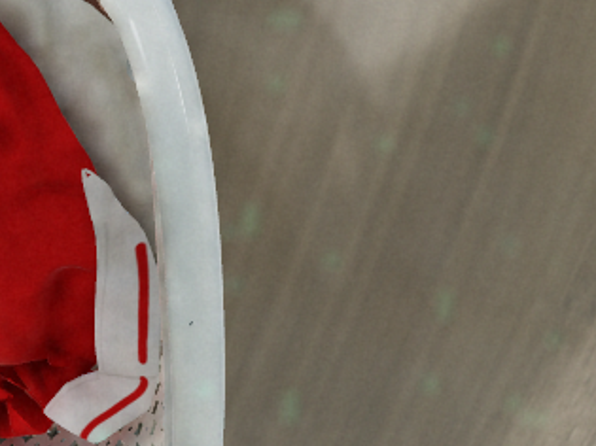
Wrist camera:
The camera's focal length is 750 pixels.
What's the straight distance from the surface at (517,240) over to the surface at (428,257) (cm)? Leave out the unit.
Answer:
3.7
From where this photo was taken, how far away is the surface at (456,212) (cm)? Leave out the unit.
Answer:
28.5
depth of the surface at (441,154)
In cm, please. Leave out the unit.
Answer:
27.9
